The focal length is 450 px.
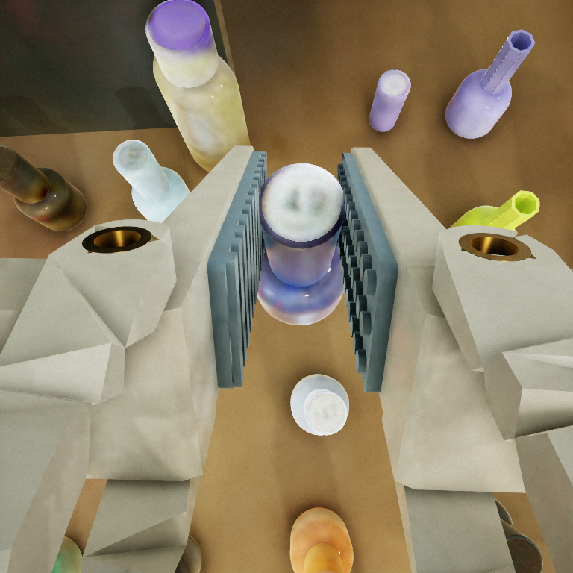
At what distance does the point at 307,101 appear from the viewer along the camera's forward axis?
282 millimetres

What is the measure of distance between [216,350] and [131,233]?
0.78 inches

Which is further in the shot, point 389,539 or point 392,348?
point 389,539

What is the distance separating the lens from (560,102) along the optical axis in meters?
0.279

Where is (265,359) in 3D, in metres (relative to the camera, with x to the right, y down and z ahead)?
(-0.012, 0.041, 0.254)

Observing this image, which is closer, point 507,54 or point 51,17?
point 51,17

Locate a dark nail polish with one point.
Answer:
(63, 217)

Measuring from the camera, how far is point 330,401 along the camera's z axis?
7.20 inches

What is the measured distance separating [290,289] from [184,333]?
7.8 centimetres

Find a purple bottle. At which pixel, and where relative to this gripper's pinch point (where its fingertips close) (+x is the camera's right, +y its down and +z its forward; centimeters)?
(492, 89), offset (10.7, -8.5, 14.0)

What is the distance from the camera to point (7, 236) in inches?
10.63

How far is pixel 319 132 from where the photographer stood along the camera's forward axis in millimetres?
278

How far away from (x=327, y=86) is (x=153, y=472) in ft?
0.919

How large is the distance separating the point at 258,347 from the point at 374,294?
20.6 centimetres

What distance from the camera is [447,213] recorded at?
0.267 meters

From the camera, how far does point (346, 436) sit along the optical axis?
245mm

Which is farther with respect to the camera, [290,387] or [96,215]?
[96,215]

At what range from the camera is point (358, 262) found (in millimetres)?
60

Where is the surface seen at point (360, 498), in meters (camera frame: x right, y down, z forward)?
(0.040, 0.113, 0.239)

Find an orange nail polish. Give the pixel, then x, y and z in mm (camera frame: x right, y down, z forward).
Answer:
[337,535], at (24, 116, 209)
